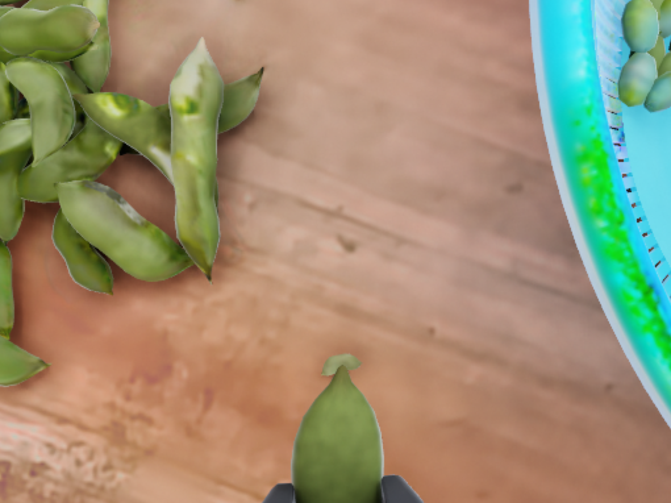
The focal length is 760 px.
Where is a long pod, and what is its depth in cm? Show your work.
Position in the image: (196, 210)
Edges: (196, 47), (196, 263)
Size in the image = 263 − 47 = 216 px
True size ≈ 5.8 cm
Depth = focal length × true size / size in the image = 760 × 5.8 / 216 = 20.4 cm
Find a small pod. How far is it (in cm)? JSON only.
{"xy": [123, 113], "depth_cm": 19.9}
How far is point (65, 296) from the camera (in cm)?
21.9
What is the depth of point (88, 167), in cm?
20.7
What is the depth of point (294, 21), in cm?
21.8
